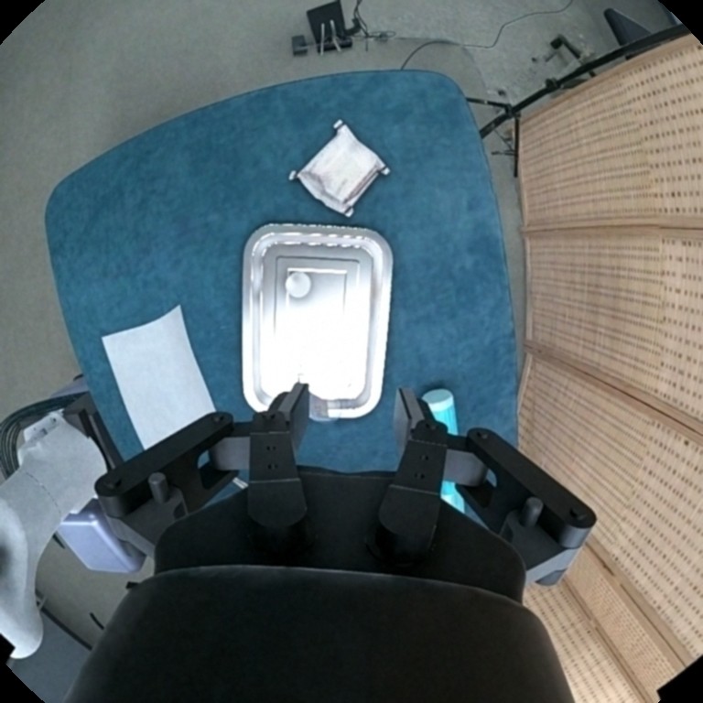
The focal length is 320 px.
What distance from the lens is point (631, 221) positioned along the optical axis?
59.0cm

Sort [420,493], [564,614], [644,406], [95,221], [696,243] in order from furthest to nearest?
[564,614]
[644,406]
[696,243]
[95,221]
[420,493]

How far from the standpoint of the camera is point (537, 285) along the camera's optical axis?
113.7 centimetres

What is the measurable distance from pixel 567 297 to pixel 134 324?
1252 millimetres

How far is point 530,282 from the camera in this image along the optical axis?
1.173 metres

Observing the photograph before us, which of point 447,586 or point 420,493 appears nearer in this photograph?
point 447,586

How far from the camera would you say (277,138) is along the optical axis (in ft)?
1.168

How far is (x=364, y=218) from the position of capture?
0.401 meters

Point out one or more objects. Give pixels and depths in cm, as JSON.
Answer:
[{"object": "white folded packet", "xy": [334, 167], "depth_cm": 35.9}, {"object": "black rectangular box", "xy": [317, 16], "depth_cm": 78.0}, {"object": "black bar", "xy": [551, 88], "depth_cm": 48.2}, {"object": "white paper towel", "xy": [157, 411], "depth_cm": 43.4}, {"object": "clear plastic bottle", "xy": [331, 404], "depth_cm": 34.3}]

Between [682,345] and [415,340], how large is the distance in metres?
0.757

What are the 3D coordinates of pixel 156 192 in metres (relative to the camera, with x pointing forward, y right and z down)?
(0.352, -0.270, -0.221)

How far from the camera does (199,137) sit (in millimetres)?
339

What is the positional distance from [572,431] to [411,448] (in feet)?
4.004

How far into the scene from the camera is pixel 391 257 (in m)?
0.400

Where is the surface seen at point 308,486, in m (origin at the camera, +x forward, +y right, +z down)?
(0.078, -0.011, 0.035)

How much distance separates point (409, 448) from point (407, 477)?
0.046ft

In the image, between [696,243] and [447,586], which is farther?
[696,243]

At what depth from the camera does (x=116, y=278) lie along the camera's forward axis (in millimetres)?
375
